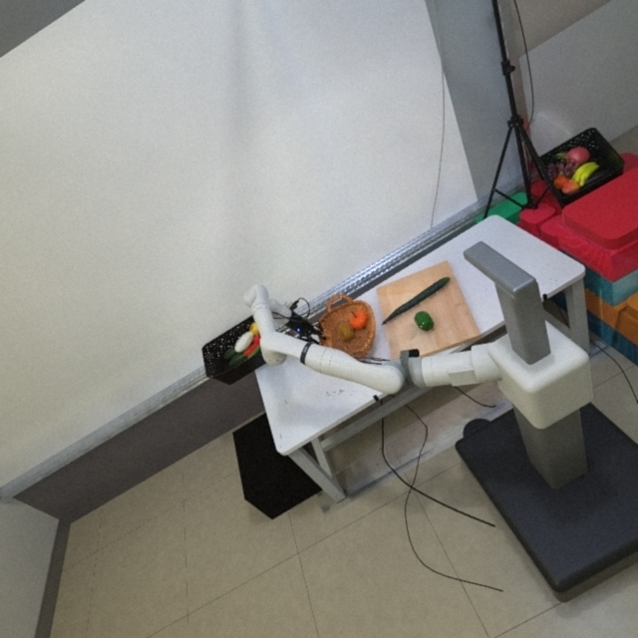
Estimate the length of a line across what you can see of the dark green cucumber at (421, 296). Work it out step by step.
Real size ≈ 35.6 cm
Opposite edges: (381, 324), (449, 277)
Apparent size = √((449 − 381)² + (324 − 277)²) = 83 px
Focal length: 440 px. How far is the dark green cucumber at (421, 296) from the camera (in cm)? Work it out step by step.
Depth = focal length × real size / apparent size = 440 × 35.6 / 83 = 188.7 cm
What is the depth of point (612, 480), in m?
1.497
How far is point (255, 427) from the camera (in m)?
2.323
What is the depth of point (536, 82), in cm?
201.2
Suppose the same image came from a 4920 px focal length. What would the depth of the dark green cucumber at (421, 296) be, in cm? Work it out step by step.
Depth = focal length × real size / apparent size = 4920 × 35.6 / 83 = 2110.3 cm
